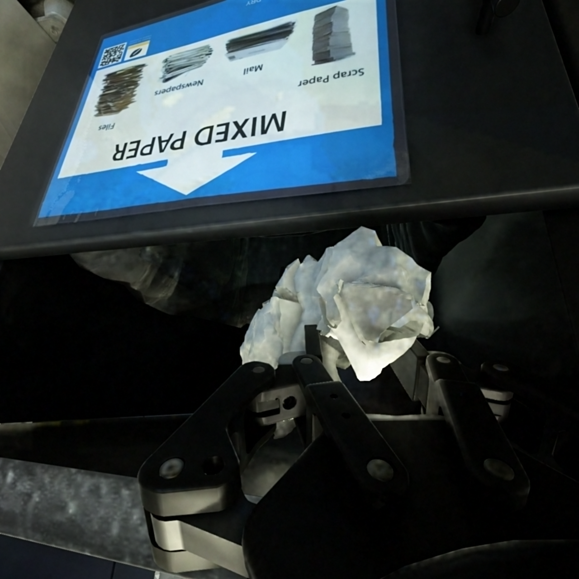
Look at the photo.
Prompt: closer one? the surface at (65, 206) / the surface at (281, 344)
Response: The surface at (281, 344).

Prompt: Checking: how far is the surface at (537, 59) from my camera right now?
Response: Approximately 7.2 inches.

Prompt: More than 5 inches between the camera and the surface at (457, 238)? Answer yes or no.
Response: Yes.

